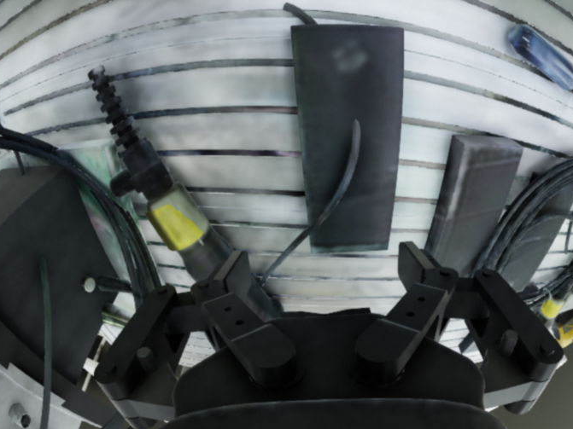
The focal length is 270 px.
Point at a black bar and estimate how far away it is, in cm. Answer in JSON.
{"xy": [337, 95], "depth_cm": 13.3}
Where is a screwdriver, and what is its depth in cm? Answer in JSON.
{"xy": [536, 55], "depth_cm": 10.8}
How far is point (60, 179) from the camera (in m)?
0.135
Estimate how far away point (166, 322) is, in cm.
9.5
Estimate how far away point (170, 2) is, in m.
0.109
